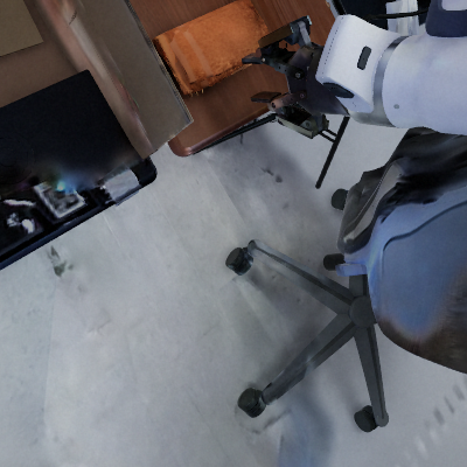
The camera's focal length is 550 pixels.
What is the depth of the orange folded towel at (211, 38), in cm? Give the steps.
Physical size ≈ 8.7 cm
Edges: (199, 16), (232, 74)
Apparent size = √((232 - 199)² + (74 - 16)²) = 67 px
Depth = focal length × physical size / apparent size = 550 × 8.7 / 67 = 71.4 cm
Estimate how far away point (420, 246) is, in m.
1.034
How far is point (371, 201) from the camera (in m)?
1.199
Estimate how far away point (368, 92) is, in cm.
53.0
